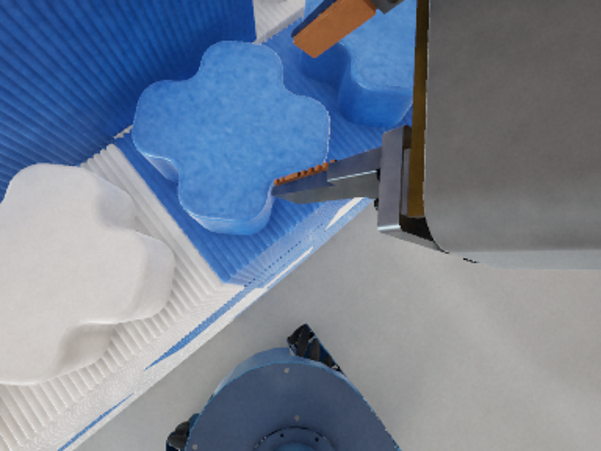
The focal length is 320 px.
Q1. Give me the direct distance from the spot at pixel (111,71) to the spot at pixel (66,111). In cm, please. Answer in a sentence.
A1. In the real scene, the spot at pixel (111,71) and the spot at pixel (66,111) are separated by 4.2 centimeters, point to point.

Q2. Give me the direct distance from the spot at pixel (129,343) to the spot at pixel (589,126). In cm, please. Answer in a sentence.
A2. In the real scene, the spot at pixel (129,343) and the spot at pixel (589,126) are separated by 27.2 centimeters, point to point.

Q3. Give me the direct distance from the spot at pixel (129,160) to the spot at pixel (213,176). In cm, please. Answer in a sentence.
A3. In the real scene, the spot at pixel (129,160) and the spot at pixel (213,176) are separated by 10.0 centimeters, point to point.

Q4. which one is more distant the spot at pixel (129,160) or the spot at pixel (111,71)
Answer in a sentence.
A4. Of the two, the spot at pixel (129,160) and the spot at pixel (111,71), the farther is the spot at pixel (129,160).

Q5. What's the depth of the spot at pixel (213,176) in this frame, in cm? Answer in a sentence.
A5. The camera is separated from the spot at pixel (213,176) by 21.3 centimeters.

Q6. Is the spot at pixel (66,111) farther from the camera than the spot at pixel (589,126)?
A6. yes

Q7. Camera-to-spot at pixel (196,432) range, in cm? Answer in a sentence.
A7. The z-distance from the camera to the spot at pixel (196,432) is 79.5 centimeters.

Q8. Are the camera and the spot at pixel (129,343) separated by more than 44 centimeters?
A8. no

